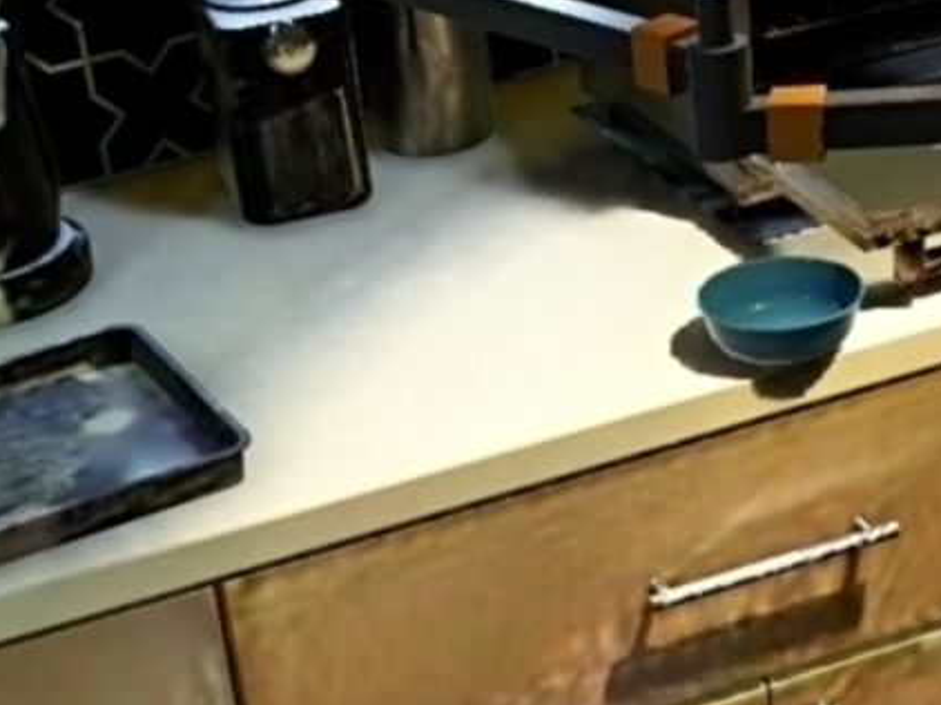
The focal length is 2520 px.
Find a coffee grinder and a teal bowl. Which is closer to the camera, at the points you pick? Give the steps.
Coffee grinder: pixel (257, 36), depth ≈ 198.7 cm
Teal bowl: pixel (801, 317), depth ≈ 179.9 cm
Depths: 179.9 < 198.7
Closer: teal bowl
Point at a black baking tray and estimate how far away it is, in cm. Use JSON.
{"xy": [161, 436], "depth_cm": 177.4}
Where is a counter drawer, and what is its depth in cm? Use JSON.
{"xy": [386, 674], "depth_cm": 175.3}
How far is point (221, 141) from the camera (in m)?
2.104
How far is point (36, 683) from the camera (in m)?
1.659
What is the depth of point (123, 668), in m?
1.677
